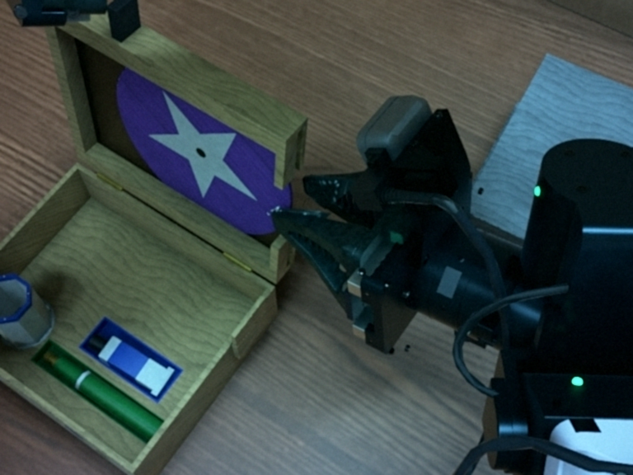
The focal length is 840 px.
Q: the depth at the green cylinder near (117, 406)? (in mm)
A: 575 mm
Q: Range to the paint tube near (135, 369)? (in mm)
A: 589 mm
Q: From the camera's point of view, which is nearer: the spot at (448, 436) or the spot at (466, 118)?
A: the spot at (448, 436)
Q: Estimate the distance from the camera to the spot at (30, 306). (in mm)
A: 570 mm
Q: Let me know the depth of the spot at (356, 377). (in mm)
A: 603 mm
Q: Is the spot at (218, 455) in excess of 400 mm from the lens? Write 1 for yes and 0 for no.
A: 1
